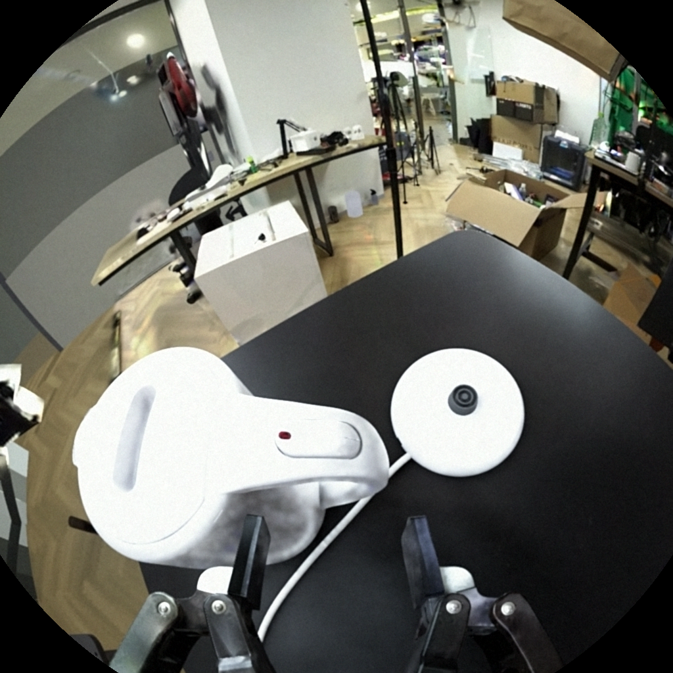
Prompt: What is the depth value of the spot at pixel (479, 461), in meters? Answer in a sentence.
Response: From where the picture was taken, the spot at pixel (479, 461) is about 0.197 m away.

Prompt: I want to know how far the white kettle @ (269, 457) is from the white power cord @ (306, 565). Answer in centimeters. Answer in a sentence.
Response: Measured in 3D, the distance from the white kettle @ (269, 457) to the white power cord @ (306, 565) is 16.2 cm.

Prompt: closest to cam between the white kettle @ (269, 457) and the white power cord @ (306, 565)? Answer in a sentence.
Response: Of the white kettle @ (269, 457) and the white power cord @ (306, 565), nearest the camera position is the white kettle.

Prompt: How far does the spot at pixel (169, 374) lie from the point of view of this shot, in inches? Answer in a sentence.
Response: Measured from the camera, the spot at pixel (169, 374) is 5.1 in away.

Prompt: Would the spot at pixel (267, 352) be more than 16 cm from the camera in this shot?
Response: yes

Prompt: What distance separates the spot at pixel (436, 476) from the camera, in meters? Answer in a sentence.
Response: The spot at pixel (436, 476) lies at roughly 0.212 m from the camera.

